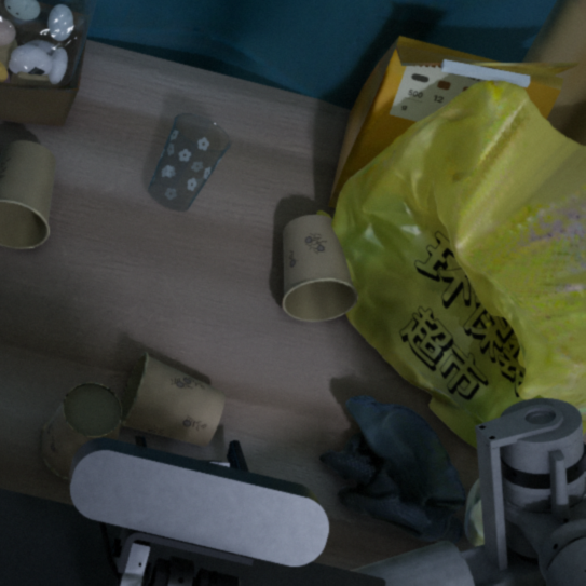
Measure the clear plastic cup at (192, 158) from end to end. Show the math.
Real span ≈ 9.4 cm
Edges: (173, 210), (207, 118)
Span in the image = √((207 − 173)² + (210 − 118)²) = 98 px
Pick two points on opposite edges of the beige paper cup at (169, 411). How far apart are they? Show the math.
Real span ≈ 6.0 cm
Edges: (160, 435), (184, 373)
Span in the image = √((184 − 160)² + (435 − 373)²) = 66 px
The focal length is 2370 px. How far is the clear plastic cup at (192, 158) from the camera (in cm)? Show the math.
Distance = focal length × real span / span in the image = 2370 × 9.4 / 98 = 227.3 cm
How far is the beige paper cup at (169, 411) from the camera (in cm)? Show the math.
Distance = focal length × real span / span in the image = 2370 × 6.0 / 66 = 215.5 cm
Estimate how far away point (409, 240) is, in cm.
221.3
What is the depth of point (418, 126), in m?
2.16
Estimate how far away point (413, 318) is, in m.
2.24
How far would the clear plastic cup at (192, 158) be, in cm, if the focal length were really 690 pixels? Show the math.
Distance = focal length × real span / span in the image = 690 × 9.4 / 98 = 66.2 cm
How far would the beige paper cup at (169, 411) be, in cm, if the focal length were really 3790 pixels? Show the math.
Distance = focal length × real span / span in the image = 3790 × 6.0 / 66 = 344.5 cm
